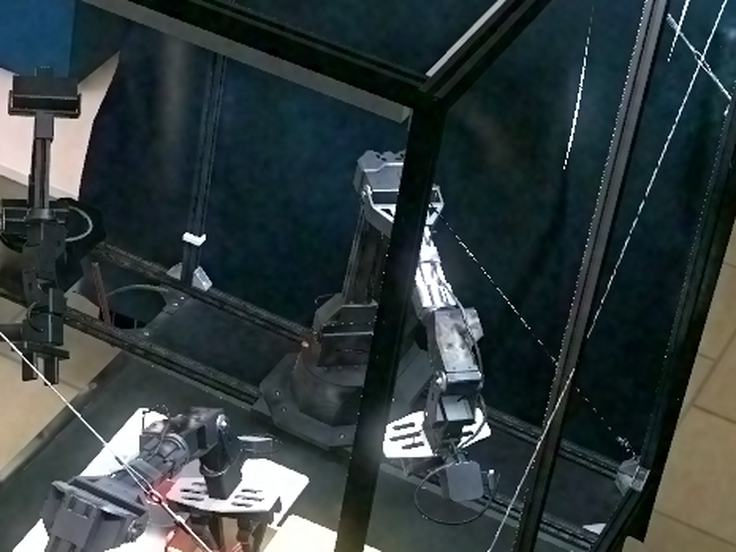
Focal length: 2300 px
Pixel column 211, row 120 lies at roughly 3.34 m from the camera.
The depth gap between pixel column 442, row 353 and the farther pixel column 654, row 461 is 0.44 m.
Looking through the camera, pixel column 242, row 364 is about 3.42 m away.
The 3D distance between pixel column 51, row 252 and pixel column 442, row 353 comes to 0.64 m.
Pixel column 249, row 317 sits 3.50 m from the camera.
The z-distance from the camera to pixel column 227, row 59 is 3.30 m.
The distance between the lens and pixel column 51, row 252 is 3.20 m.
